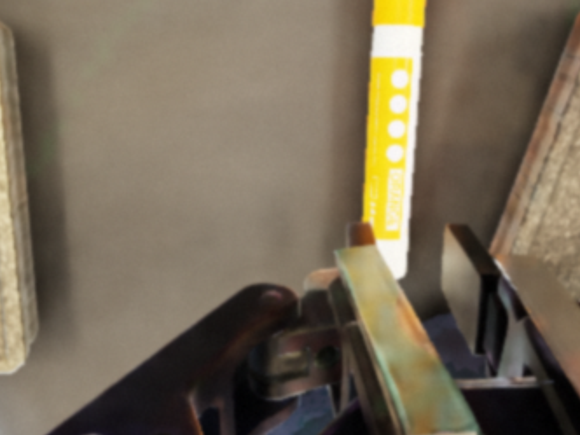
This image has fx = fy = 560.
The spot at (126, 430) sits 8 centimeters from the camera.
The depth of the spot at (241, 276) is 24 centimeters.
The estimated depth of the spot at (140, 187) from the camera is 23 centimeters.
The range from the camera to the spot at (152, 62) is 22 centimeters.
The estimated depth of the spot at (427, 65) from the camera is 20 centimeters.
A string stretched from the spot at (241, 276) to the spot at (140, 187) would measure 5 centimeters.
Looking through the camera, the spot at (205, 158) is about 22 centimeters away.
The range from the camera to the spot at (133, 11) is 21 centimeters.
